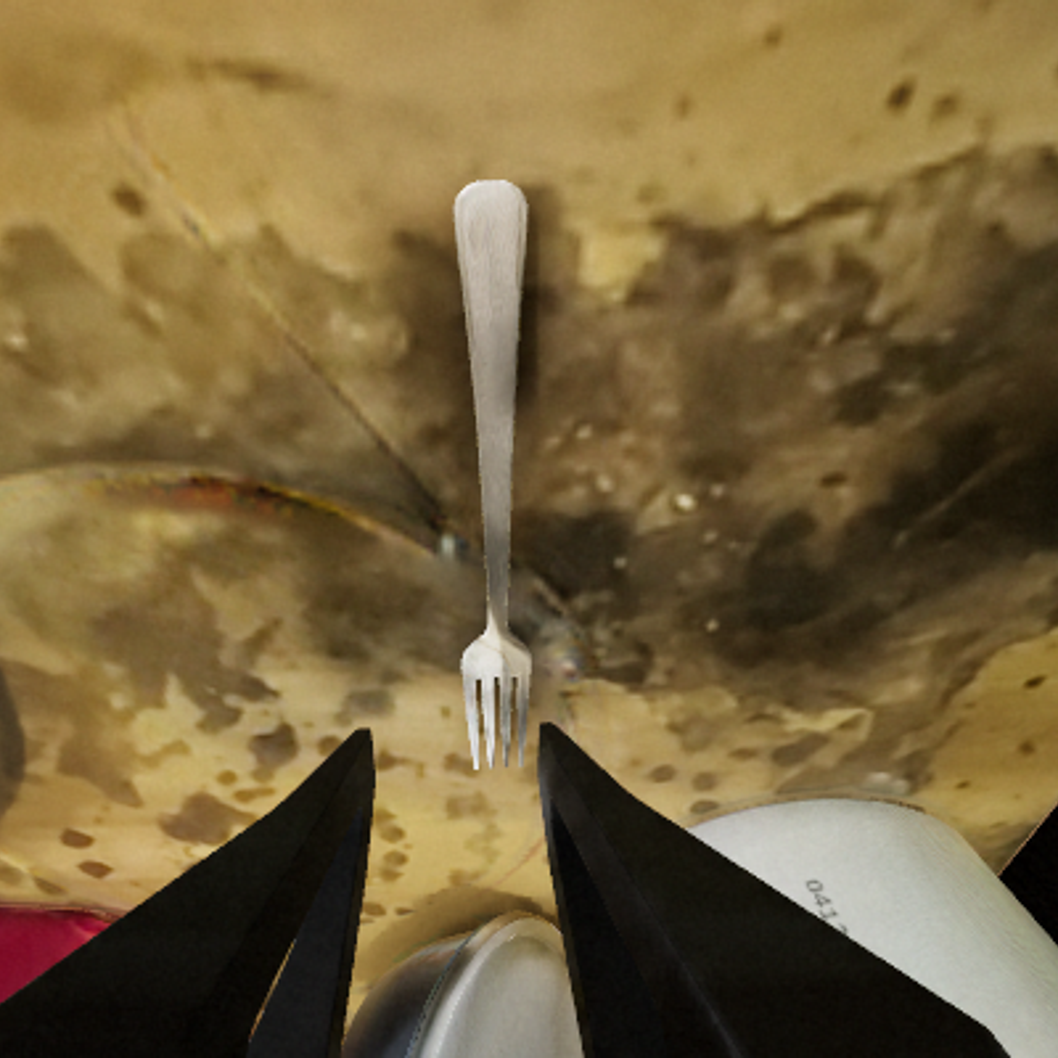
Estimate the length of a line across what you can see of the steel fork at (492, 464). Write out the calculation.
Actual size ≈ 14.9 cm
Opposite edges: (490, 182), (495, 676)
Size in pixels = √((495 − 490)² + (676 − 182)²) = 494 px
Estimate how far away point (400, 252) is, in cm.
12.9
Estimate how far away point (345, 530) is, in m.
0.17
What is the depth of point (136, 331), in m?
0.14
